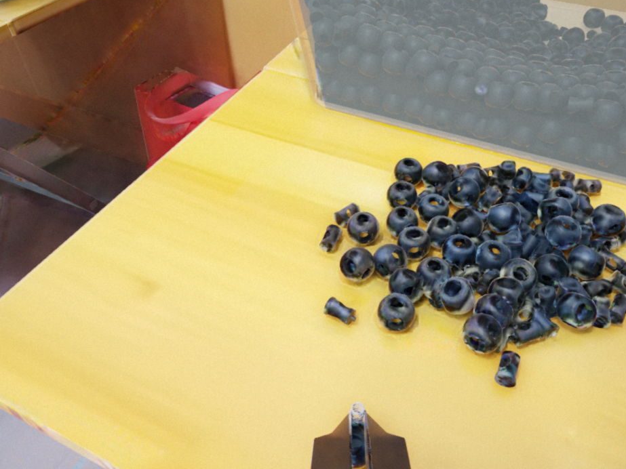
For the TCP to aim directly at the dark cylindrical component at <617, 312>, the required in-plane correction is 4.9 in to the right and 0.9 in up.
